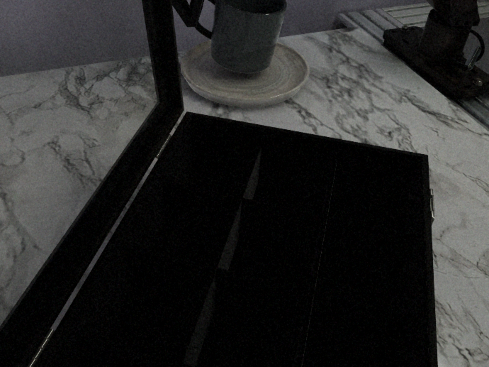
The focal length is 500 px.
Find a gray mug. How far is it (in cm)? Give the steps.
Location: (246, 42)
Edge pixels: (213, 19), (278, 37)
Size in the image = sqrt((278 - 213)**2 + (37 - 19)**2) = 67 px
Physical size ~ 9.1 cm
Depth = focal length * physical size / size in the image = 500 * 9.1 / 67 = 67.9 cm
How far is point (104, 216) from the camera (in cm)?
39.6
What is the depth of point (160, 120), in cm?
49.8
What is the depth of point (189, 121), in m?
0.511
